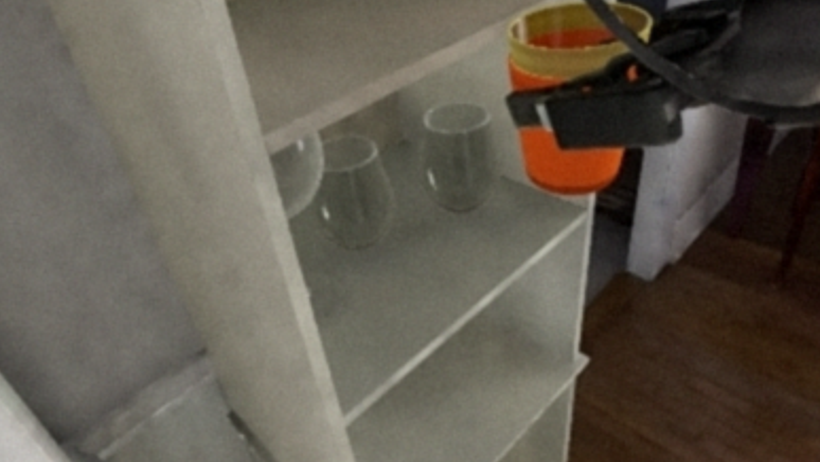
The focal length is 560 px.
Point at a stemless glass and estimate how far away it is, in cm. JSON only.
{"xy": [458, 160], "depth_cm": 57.0}
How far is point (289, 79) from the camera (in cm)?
35.5
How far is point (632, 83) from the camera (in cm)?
24.5
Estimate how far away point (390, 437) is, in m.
0.695
